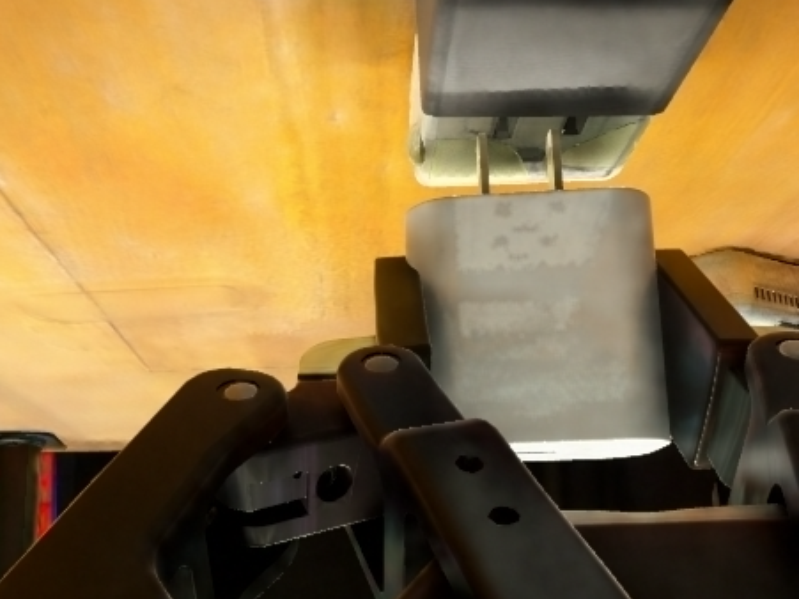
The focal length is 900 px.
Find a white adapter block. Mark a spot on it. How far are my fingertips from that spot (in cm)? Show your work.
Where the fingertips would meet: at (518, 299), depth ≈ 16.4 cm
White adapter block: at (553, 277), depth ≈ 14.4 cm
Ahead = object depth − fingertip depth = 14.4 − 16.4 = -2.0 cm
Right of the fingertips ≈ 0.2 cm
Down from the fingertips ≈ -0.1 cm
Distance = √(ahead² + right² + down²) = √((-2.0)² + 0.2² + (-0.1)²) = 2.0 cm
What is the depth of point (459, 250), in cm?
14.6
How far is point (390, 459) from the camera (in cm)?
9.8
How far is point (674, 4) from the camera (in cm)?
13.1
